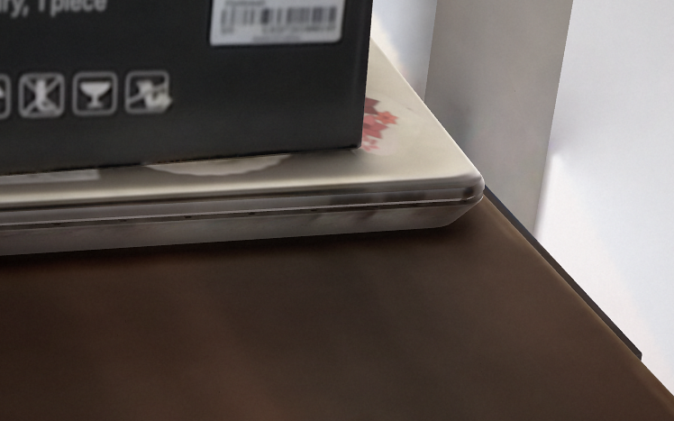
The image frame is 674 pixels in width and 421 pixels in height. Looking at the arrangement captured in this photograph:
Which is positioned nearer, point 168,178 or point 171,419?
point 171,419

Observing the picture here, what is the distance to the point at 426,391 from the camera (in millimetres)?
416

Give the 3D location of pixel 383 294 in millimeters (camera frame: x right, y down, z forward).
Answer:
(14, 25, 461)

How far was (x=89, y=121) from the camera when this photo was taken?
461 mm

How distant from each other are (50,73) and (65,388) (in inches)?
3.81

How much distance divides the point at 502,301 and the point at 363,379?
0.205 feet

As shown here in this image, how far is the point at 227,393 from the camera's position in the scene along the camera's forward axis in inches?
16.11

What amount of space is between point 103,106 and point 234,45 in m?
0.043

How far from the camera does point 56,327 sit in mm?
432

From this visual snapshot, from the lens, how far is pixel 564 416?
41.0 cm

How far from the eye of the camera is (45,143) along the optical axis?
460 millimetres

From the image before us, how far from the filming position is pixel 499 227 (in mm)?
504

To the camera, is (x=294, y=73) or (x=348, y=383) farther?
(x=294, y=73)

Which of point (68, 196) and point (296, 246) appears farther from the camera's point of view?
point (296, 246)

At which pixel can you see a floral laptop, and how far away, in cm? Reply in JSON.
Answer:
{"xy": [52, 215], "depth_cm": 44.8}

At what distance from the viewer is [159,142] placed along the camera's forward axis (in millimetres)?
472

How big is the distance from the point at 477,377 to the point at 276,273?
0.076 meters

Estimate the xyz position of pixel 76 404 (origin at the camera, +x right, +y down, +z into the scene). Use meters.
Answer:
(-0.067, 0.050, 0.400)
